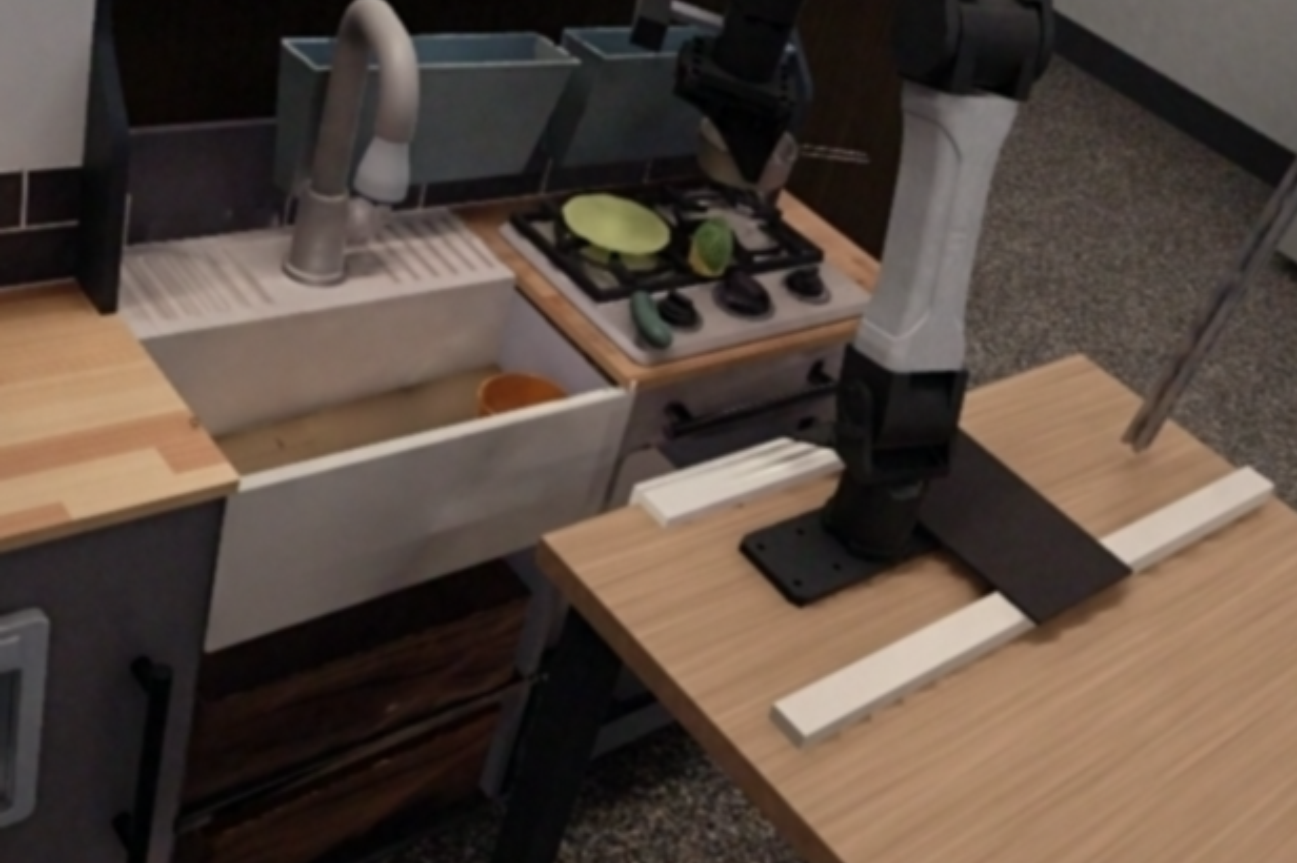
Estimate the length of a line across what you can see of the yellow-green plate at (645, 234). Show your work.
True span ≈ 9.6 cm
Opposite edges: (562, 210), (669, 237)
Span in the image = sqrt((669 - 562)^2 + (237 - 210)^2) = 110 px
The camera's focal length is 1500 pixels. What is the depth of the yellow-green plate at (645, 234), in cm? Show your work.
Distance from the camera = focal length * true span / span in the image = 1500 * 9.6 / 110 = 130.9 cm
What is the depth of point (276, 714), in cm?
116.5
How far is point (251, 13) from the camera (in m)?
1.265
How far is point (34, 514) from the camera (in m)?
0.889
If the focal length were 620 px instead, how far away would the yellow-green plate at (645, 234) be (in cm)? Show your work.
Distance from the camera = focal length * true span / span in the image = 620 * 9.6 / 110 = 54.1 cm
